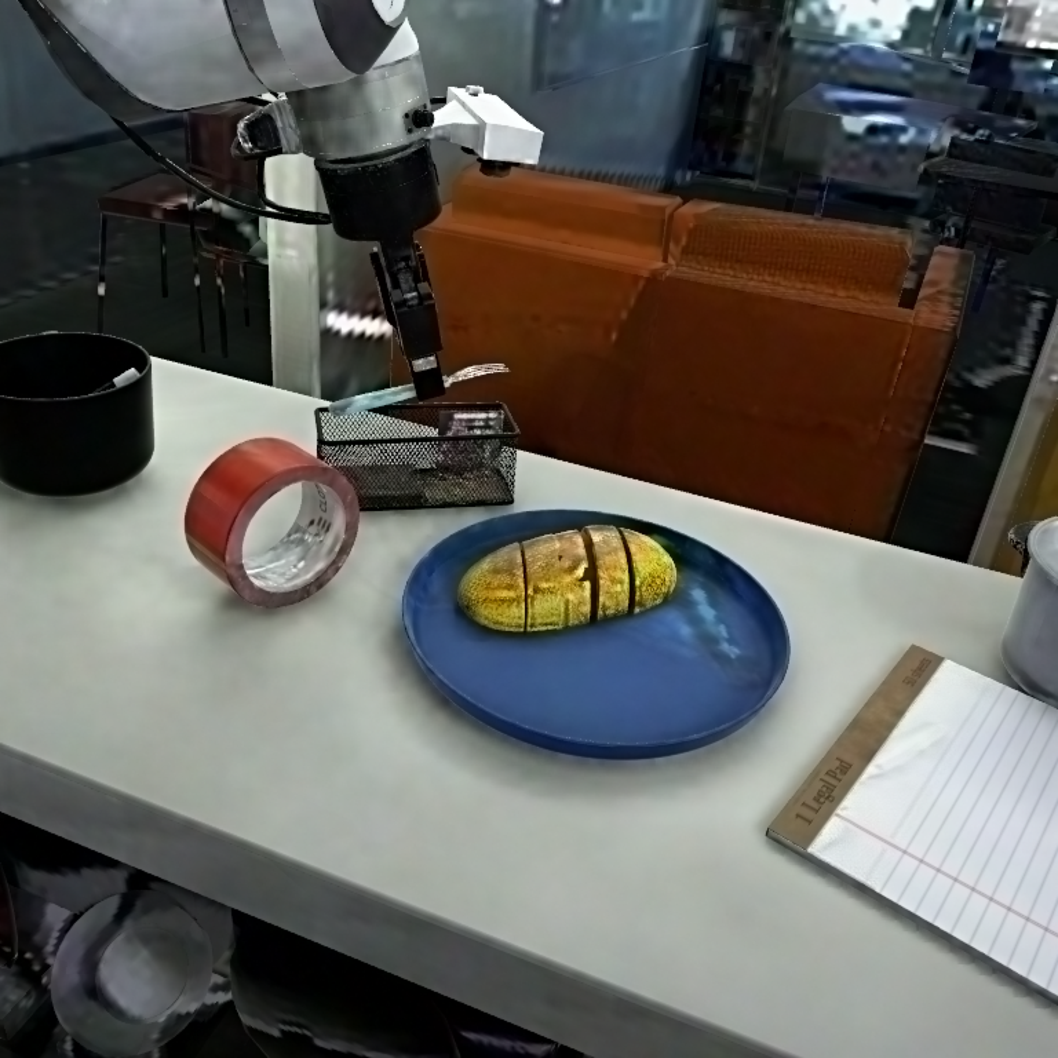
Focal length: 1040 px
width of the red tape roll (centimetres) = 10.9
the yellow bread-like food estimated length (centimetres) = 15.2
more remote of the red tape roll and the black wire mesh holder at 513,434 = black wire mesh holder
